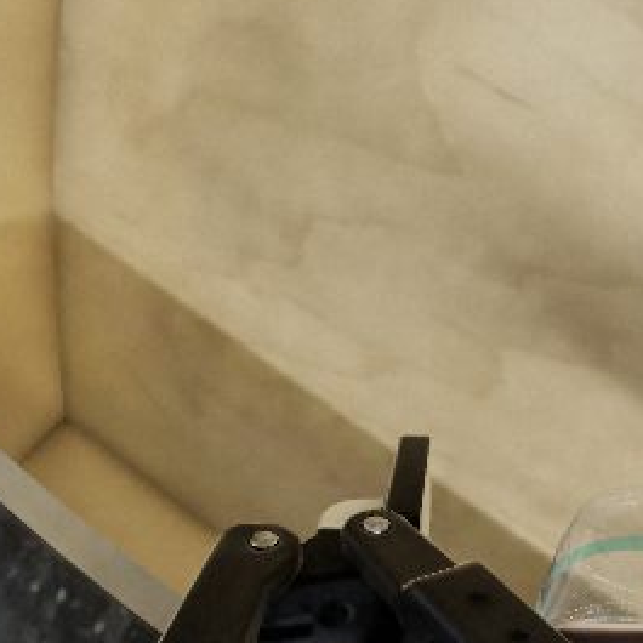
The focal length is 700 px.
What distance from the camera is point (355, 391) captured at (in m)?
0.24

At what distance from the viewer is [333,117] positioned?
181mm

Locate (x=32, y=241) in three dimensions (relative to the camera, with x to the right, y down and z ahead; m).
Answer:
(-0.121, -0.037, 0.279)

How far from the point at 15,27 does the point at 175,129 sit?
6.5 centimetres

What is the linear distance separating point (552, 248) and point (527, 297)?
17 mm

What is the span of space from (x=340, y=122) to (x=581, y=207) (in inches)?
2.58

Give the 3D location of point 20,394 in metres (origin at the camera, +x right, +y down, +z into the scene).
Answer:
(-0.154, 0.031, 0.336)

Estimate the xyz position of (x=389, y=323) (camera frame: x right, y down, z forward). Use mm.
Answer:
(20, 1, 211)

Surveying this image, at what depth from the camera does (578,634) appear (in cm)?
8.4

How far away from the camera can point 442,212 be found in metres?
0.18

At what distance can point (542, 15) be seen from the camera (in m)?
0.14

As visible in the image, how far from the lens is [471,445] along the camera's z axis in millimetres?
220

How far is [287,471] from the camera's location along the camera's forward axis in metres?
0.29

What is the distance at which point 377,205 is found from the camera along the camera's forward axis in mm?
189

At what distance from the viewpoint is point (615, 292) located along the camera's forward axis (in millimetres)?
162
